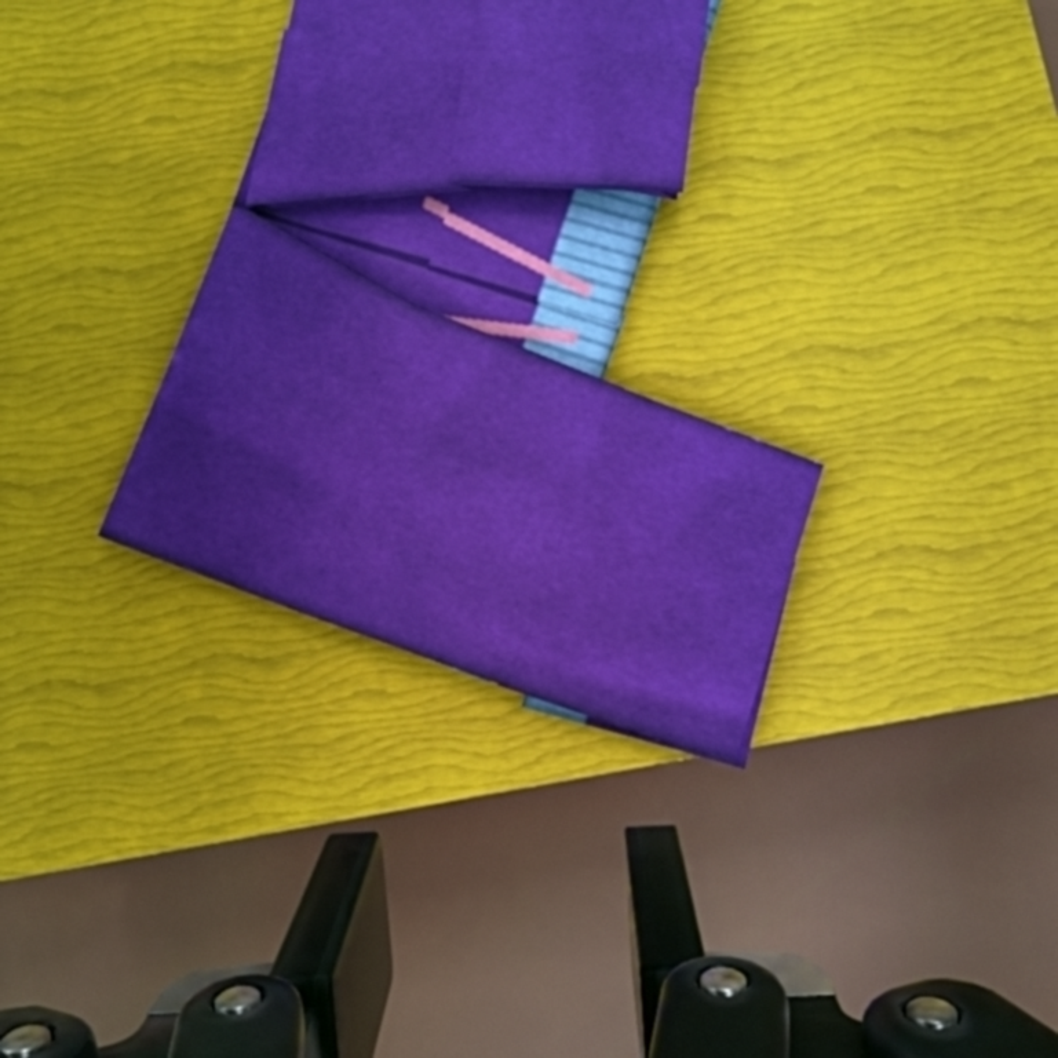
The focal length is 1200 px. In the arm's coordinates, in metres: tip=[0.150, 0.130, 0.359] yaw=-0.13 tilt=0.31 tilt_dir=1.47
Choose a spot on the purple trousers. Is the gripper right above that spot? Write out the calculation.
Purple trousers: pixel (460, 369)
Where the gripper would land: (572, 776)
Error right in the picture ≈ -0.034 m
Error up in the picture ≈ 0.152 m
Picture right, in the arm's axes = (cos(yaw), sin(yaw)) = (cos(-0.13), sin(-0.13)) = (0.992, -0.130)
Picture up, in the arm's axes = (-sin(yaw), cos(yaw)) = (0.130, 0.992)
Move = error right * picture right + error up * picture up = -0.034 * (0.992, -0.130) + 0.152 * (0.130, 0.992) = (-0.014, 0.155) m
Target = tip + move = (0.150, 0.130) + (-0.014, 0.155) = (0.136, 0.285) m
Distance to move = sqrt((-0.014)^2 + 0.155^2) = 0.156 m
Lined up (within 0.02 m)? 0.156 >= 0.02, so no
